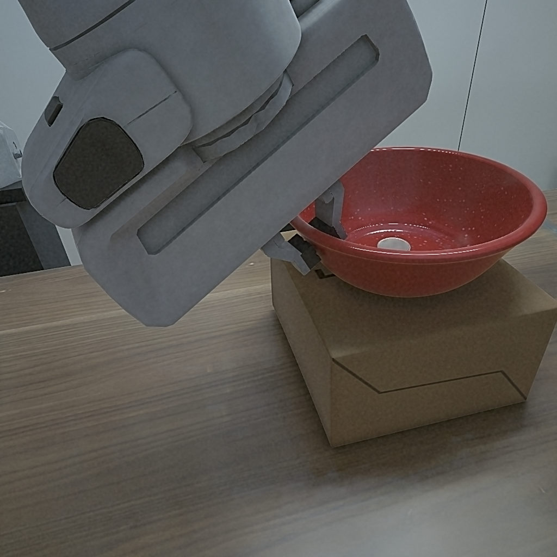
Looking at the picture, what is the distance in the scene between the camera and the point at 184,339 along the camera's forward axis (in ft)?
1.24

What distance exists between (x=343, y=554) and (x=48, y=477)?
19.4 cm

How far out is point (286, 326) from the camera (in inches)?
14.00

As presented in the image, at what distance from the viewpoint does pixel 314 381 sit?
11.46 inches

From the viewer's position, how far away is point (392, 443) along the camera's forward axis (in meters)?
0.28

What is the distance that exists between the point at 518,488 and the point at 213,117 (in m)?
0.27

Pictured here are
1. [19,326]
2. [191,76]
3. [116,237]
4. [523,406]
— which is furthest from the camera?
[19,326]

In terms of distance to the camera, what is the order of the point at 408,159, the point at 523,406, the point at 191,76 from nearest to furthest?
the point at 191,76
the point at 523,406
the point at 408,159

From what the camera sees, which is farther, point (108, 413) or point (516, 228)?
point (108, 413)

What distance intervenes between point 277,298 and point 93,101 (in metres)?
0.25

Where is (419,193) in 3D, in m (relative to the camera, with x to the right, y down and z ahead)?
(0.113, -0.068, 0.337)

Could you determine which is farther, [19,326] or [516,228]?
[19,326]

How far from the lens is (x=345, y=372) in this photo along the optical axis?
0.790ft

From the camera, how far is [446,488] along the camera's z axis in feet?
0.84

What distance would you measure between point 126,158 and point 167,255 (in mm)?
56

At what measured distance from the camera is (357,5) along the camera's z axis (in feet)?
0.59

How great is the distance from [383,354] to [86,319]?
30.2 cm

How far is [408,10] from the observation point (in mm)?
195

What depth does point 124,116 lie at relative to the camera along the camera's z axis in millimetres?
143

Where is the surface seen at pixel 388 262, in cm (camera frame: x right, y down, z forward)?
(5.7, -0.8, 21.8)

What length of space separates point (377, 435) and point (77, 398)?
23.0 cm

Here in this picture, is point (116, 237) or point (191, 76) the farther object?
point (116, 237)

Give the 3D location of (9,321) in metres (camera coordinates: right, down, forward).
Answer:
(-0.266, 0.043, 0.414)
